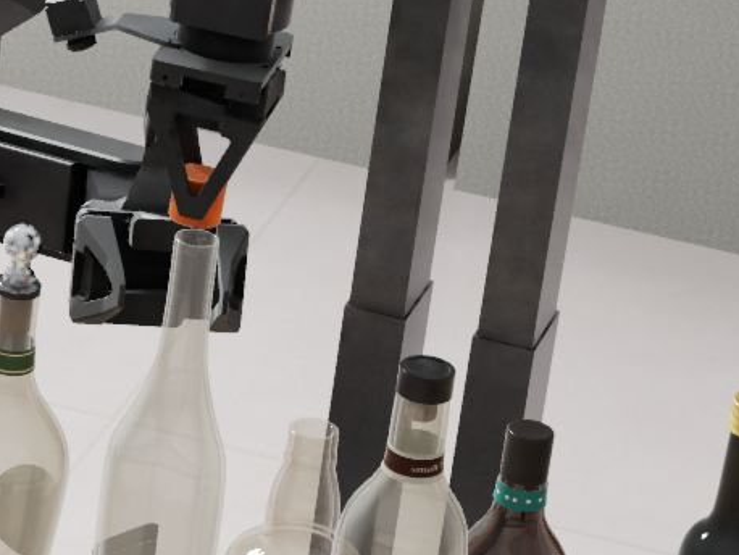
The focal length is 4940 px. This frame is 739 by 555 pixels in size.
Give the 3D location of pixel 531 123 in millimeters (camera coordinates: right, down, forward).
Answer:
(111, -106, 3394)

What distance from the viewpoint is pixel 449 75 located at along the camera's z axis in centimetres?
343.2

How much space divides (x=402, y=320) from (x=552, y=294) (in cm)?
10.9

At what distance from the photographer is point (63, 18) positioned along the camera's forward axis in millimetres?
2853

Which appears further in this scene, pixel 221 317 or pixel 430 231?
pixel 430 231

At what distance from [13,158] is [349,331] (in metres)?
0.365

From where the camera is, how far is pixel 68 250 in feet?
10.560

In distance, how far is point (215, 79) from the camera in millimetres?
2808

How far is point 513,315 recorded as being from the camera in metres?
3.452

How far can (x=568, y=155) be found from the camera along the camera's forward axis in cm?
341.9

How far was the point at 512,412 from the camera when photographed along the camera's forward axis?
3478 millimetres

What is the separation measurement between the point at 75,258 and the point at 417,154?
44.6 cm

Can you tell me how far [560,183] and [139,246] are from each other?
1.493ft

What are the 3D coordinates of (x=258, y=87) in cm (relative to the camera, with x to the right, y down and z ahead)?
(-6.3, -10.8, 280.7)

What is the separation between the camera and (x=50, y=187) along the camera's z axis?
10.528 ft

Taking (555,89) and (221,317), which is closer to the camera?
(221,317)
